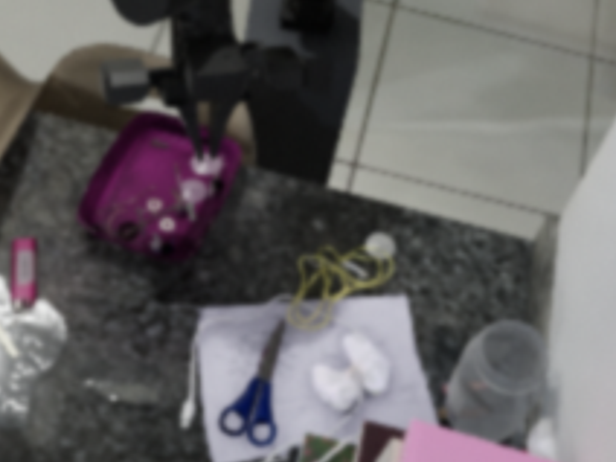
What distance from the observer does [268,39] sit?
1.342 m

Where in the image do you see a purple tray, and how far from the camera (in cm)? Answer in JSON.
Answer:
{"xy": [103, 190], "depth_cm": 118.8}

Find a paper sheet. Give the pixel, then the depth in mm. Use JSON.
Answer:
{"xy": [382, 321], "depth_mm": 1150}

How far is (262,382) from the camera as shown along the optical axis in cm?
109.5

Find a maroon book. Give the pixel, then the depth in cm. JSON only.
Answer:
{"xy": [370, 454], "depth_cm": 96.8}

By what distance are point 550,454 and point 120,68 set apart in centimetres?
50.8

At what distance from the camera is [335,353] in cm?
112.5

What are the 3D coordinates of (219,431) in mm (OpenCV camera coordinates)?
(-82, 185, 1066)

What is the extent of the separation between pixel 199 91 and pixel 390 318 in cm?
33.0

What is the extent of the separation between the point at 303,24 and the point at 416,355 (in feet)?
1.436

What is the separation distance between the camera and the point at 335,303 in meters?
1.155

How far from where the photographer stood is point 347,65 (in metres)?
1.342

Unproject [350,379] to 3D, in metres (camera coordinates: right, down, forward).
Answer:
(0.041, 0.141, 1.095)

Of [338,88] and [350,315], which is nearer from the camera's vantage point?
[350,315]

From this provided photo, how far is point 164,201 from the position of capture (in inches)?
46.90

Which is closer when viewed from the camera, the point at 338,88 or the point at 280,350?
the point at 280,350

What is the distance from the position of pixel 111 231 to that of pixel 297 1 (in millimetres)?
360

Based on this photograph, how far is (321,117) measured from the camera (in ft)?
4.690

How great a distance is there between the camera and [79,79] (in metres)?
1.268
